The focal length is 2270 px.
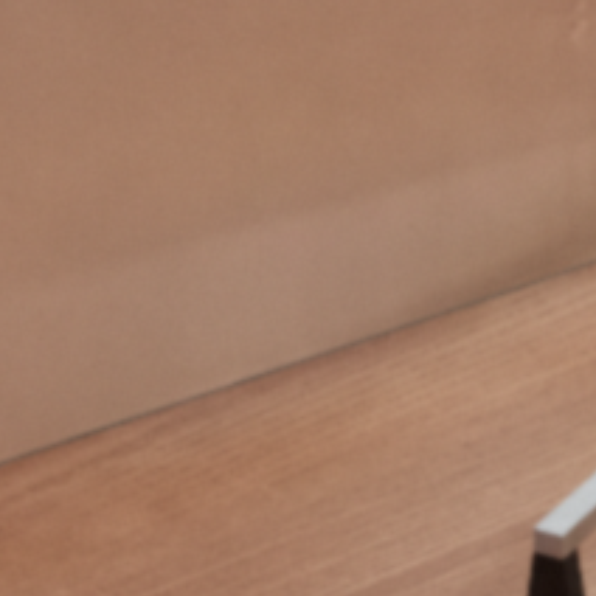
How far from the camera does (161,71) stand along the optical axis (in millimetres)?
884

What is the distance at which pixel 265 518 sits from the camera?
0.848 meters

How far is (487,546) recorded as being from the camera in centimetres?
82.1

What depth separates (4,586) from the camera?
813 mm

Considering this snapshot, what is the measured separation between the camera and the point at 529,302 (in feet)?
3.332

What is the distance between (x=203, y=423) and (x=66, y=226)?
0.103m

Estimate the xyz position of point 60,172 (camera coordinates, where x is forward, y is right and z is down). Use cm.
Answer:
(87.2, -9.1, -4.8)

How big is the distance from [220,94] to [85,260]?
8.5cm

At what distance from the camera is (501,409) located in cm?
92.0

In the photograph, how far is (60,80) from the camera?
33.81 inches

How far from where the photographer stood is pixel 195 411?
932mm

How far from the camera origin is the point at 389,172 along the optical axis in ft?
3.170

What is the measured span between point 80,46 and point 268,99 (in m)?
0.093

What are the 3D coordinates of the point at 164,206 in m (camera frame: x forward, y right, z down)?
(0.905, -0.053, -0.036)

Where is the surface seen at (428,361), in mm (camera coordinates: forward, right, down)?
(965, 55, 27)
